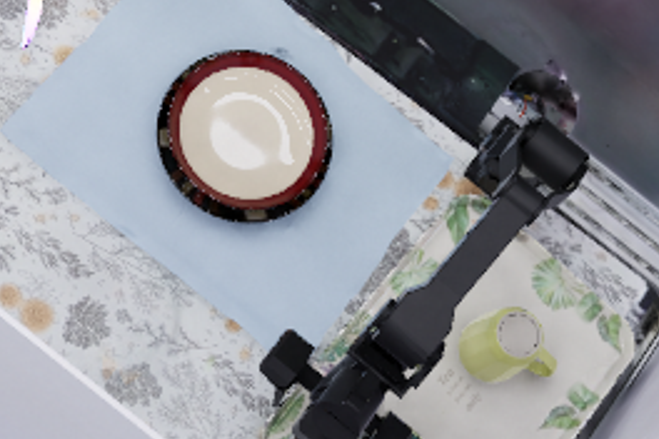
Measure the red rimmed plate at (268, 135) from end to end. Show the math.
Actual span ≈ 20.2 cm
Edges: (167, 130), (327, 130)
Span in the image = 327 − 167 = 160 px
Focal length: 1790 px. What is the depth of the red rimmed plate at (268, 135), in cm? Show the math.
Depth = focal length × actual span / span in the image = 1790 × 20.2 / 160 = 226.0 cm
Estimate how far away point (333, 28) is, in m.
2.351
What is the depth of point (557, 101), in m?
2.478
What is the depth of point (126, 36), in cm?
227.8
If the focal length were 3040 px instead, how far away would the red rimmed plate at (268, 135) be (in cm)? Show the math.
Depth = focal length × actual span / span in the image = 3040 × 20.2 / 160 = 383.8 cm
